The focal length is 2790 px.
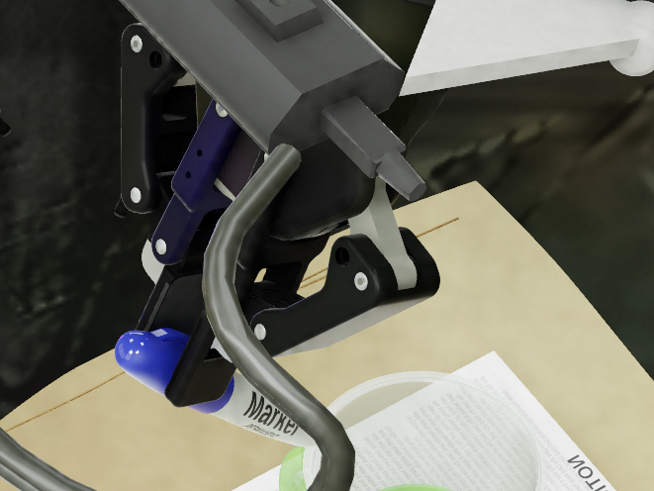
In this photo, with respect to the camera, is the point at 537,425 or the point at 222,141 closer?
the point at 222,141

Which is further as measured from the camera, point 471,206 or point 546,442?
point 471,206

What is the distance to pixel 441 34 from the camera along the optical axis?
732 mm

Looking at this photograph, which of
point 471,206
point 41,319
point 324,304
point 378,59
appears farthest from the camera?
point 41,319

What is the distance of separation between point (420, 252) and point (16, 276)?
1.307m

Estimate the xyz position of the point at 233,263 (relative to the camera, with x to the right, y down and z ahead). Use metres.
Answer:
(-0.022, 0.004, 0.667)

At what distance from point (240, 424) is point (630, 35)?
23.4 centimetres

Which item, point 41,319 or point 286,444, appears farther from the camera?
point 41,319

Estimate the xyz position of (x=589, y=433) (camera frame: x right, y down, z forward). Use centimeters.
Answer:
(10.6, 7.6, 112.6)

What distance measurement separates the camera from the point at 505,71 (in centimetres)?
73.3

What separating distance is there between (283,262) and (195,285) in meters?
0.043

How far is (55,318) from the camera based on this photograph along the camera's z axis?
6.812ft

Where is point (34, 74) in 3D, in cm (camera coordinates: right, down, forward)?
(-23.4, -13.6, 222.8)

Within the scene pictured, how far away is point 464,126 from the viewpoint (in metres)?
2.199

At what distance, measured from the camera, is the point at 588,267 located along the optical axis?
6.929ft

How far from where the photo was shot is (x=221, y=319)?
0.658m

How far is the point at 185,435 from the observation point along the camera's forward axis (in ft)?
3.684

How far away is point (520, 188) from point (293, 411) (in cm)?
151.5

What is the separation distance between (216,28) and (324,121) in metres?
0.037

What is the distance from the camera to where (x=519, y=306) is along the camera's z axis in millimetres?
1166

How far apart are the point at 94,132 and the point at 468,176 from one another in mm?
296

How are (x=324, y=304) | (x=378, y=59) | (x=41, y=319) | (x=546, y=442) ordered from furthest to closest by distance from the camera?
(x=41, y=319) → (x=546, y=442) → (x=324, y=304) → (x=378, y=59)

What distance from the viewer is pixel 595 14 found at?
761 millimetres
